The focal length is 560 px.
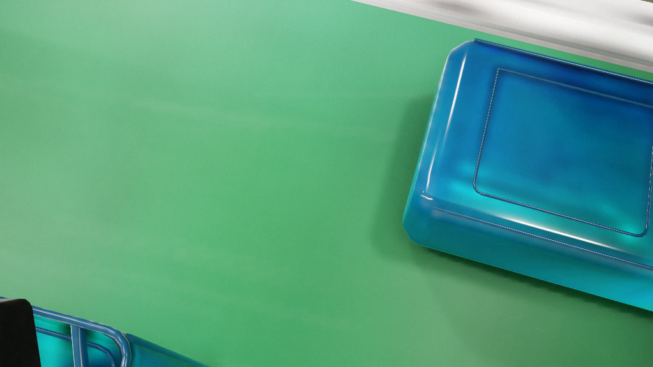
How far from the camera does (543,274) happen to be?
246 millimetres

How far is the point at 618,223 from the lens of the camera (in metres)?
0.219

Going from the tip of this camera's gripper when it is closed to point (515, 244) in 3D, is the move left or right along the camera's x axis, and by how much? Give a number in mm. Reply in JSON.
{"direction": "right", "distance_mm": 70}

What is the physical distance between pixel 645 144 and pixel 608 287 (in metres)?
0.061

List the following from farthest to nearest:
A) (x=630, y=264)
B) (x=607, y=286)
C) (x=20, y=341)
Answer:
1. (x=607, y=286)
2. (x=630, y=264)
3. (x=20, y=341)

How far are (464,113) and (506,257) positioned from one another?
64mm

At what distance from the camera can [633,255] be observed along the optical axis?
21.4cm

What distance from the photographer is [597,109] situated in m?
0.238

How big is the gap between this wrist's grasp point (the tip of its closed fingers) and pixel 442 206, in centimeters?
15.9

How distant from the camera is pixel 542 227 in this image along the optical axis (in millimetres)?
218

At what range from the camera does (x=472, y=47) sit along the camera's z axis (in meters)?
0.250

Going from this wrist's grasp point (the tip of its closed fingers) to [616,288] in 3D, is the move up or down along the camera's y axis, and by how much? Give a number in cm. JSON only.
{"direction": "down", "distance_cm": 2.4}

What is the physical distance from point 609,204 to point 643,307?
59mm

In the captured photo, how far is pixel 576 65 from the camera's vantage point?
24.7cm

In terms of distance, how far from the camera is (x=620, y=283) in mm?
229

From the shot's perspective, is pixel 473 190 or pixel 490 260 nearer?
pixel 473 190

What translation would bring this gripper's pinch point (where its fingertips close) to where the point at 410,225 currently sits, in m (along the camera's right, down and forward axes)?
(0.032, -0.001, 0.179)

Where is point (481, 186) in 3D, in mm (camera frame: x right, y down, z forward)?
(62, 1, 224)

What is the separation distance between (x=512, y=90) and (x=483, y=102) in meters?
0.015

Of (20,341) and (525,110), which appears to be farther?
(525,110)

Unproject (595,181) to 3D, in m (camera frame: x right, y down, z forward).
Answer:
(0.108, -0.001, 0.225)

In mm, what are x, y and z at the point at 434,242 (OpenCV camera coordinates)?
(48, 26, 249)

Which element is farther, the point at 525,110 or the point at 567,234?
the point at 525,110

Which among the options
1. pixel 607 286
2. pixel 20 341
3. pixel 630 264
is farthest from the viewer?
pixel 607 286

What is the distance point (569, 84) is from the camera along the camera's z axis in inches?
9.55

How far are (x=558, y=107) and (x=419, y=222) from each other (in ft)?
0.252

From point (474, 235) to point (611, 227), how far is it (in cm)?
5.2
